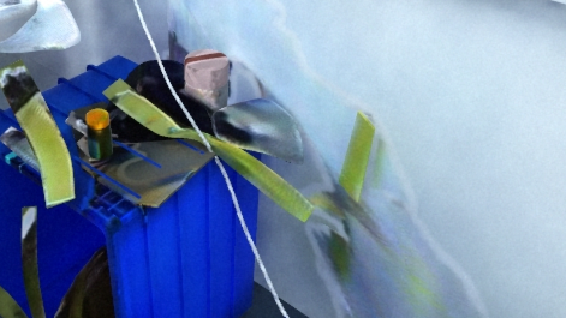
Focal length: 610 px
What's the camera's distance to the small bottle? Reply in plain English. In camera coordinates, the small bottle has a depth of 98.4 cm.
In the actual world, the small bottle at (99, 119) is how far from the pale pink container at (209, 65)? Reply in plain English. As the crow flies, the small bottle at (99, 119) to the pale pink container at (209, 65) is 23.2 cm.
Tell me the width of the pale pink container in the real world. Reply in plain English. The pale pink container measures 8.2 cm across.
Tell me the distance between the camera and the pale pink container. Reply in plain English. The distance from the camera to the pale pink container is 110.8 cm.
